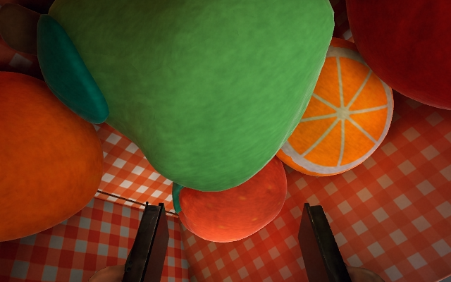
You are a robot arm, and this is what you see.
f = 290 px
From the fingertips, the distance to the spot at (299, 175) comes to 44 mm.
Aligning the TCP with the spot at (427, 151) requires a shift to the right.
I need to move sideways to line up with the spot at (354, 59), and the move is 44 mm right.
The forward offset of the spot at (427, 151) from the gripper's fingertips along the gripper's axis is 12 mm.
